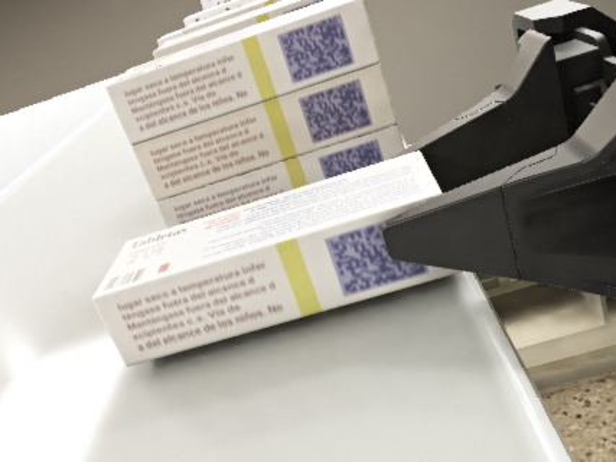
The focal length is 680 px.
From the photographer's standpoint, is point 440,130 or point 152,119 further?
point 152,119

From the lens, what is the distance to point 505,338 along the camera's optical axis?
0.574ft

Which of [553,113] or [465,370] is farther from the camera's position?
[553,113]

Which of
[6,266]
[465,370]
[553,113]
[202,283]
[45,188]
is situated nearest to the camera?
[465,370]

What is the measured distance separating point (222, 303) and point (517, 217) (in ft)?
0.287

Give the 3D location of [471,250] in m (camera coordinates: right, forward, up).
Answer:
(0.044, 0.186, -0.005)

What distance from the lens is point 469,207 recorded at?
18.1 cm

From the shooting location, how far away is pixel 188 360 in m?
0.215

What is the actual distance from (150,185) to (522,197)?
16.7cm

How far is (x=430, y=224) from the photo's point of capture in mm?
186

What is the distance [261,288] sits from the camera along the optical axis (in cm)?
20.2

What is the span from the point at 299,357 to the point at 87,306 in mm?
124

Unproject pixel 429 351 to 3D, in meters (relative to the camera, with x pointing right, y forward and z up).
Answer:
(0.032, 0.178, -0.031)

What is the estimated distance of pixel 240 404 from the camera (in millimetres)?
184

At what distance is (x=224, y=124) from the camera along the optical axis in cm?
28.0

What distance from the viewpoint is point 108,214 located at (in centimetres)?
40.0

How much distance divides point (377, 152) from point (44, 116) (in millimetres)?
848
